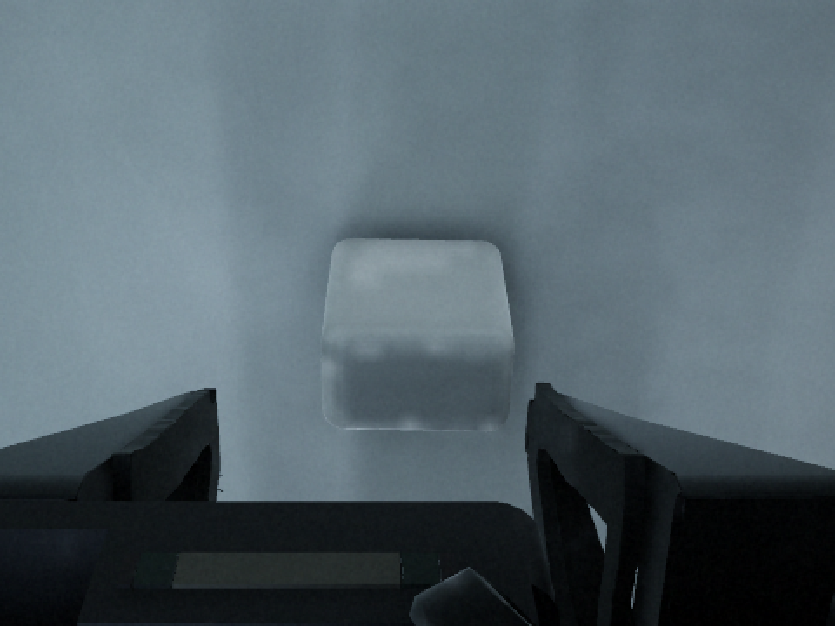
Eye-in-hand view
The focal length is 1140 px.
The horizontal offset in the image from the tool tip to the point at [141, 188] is 2 in to the left.
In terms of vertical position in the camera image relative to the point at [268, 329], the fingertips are further down.
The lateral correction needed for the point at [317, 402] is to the left.
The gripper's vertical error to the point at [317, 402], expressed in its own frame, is 1 in down.
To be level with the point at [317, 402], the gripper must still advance 2 in.
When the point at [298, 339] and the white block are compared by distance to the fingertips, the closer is the white block.
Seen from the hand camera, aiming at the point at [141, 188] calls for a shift up.
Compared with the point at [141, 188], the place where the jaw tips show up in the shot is lower.
